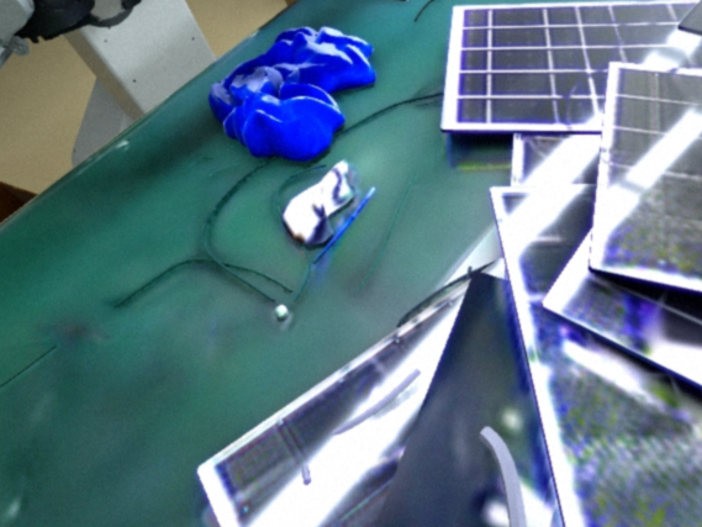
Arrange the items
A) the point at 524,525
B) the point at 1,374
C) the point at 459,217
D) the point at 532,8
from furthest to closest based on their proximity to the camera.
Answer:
1. the point at 532,8
2. the point at 1,374
3. the point at 459,217
4. the point at 524,525

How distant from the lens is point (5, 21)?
31.3 cm

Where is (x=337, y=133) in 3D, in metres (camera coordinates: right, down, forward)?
(-0.012, -0.120, 0.431)

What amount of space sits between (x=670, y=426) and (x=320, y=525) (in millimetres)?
179

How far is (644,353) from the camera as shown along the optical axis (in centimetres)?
22.7

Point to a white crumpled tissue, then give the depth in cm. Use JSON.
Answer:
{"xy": [305, 222], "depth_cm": 37.1}

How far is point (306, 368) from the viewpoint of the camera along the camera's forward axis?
31.4 centimetres

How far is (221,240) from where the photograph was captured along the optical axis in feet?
1.302

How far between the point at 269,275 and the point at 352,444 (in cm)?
15.3

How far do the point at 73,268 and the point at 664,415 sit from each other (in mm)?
451

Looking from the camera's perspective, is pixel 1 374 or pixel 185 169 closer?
pixel 1 374

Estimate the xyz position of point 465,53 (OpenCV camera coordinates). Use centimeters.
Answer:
(10.5, -19.1, 41.6)

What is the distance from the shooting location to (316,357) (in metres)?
0.316

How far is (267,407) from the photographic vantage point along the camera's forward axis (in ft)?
1.002

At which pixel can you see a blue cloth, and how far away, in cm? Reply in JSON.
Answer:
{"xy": [294, 112], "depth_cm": 40.9}

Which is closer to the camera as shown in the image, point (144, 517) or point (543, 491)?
point (543, 491)

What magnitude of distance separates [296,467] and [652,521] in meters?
0.172

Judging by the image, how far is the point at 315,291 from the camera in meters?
0.345

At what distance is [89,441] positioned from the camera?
0.325 metres
